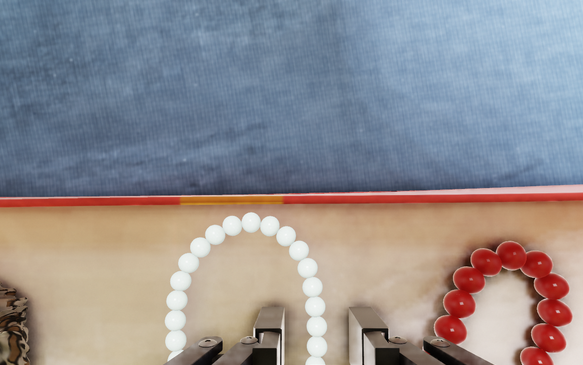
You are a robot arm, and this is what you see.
- camera to pixel (83, 150) distance pls
Answer in inches. Roughly is fine.
= 5
- What's the distance to the pale bead bracelet at (178, 296) from the camera position in inches? Roughly is fine.
= 4
- Please tell me the depth of the red bead bracelet at (542, 265) as seen from the camera. Answer in inches. Roughly is fine.
= 4
- What depth would a depth sensor at the camera report for pixel (143, 145) in inches? Roughly is fine.
= 5
- At what distance from the camera does pixel (367, 284) appear in inches? Roughly is fine.
= 5
